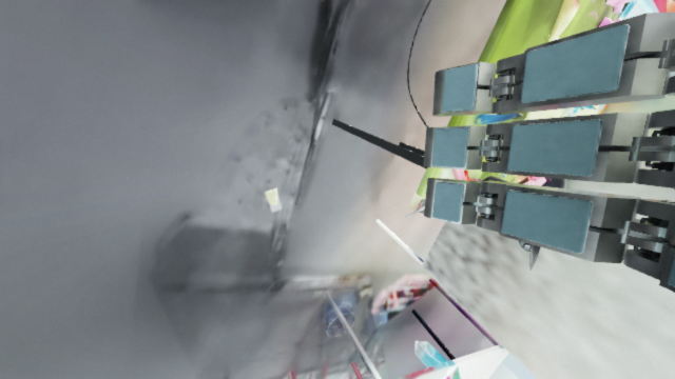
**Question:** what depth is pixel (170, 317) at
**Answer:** ~133.8 centimeters

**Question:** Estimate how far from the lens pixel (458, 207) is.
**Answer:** ~13.5 centimeters

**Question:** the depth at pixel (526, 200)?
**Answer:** ~11.1 centimeters

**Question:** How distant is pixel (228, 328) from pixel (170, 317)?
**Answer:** ~37.1 centimeters

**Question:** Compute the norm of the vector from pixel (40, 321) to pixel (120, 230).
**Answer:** ~56.0 centimeters

